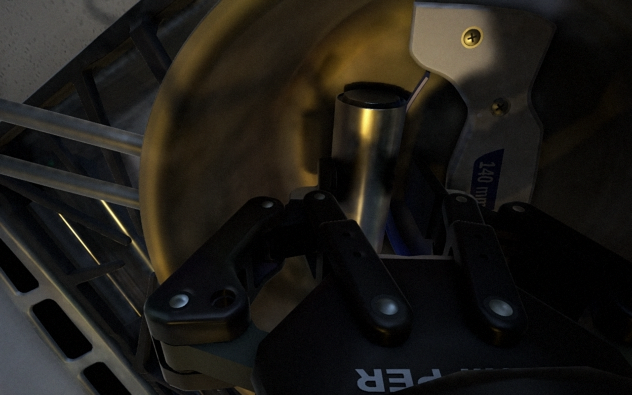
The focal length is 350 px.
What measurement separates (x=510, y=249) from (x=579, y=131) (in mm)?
63

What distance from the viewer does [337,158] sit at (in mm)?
156

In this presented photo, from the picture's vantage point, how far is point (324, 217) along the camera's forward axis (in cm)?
11.4

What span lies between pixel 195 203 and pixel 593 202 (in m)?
0.167

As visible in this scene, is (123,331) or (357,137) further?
(123,331)

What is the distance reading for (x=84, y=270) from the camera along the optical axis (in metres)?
0.334

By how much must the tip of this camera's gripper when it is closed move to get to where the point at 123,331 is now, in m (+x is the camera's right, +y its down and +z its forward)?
(-0.234, 0.156, 0.203)

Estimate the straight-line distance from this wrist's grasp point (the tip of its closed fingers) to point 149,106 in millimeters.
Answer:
233

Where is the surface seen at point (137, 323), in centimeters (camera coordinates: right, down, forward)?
(-20.1, 14.1, 39.1)

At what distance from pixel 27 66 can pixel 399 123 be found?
1.066 ft

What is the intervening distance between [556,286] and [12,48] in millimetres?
404

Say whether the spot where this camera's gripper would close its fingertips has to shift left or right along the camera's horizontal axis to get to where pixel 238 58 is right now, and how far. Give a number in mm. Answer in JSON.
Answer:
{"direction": "left", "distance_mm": 45}

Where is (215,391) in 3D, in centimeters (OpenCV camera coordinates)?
(-13.4, 25.9, 46.4)

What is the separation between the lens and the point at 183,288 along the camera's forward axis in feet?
0.278

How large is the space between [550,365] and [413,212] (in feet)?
0.307

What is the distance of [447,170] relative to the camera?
6.51 inches

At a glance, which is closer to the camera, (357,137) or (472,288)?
(472,288)

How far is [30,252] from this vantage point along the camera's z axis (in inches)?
13.45

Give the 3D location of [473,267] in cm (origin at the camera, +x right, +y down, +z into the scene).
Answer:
(4.0, 1.8, 8.9)

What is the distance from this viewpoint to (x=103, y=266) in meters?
0.319

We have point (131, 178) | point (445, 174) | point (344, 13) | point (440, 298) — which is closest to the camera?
point (440, 298)

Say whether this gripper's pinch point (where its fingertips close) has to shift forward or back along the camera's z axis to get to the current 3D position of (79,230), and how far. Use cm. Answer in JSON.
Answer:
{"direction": "forward", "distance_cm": 20.1}

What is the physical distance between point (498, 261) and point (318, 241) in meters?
0.051

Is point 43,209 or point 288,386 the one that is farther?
point 43,209

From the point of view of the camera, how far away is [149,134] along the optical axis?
8.8cm

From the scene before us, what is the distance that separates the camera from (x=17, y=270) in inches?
13.78

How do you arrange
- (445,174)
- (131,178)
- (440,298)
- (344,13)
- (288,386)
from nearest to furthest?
(288,386)
(440,298)
(344,13)
(445,174)
(131,178)
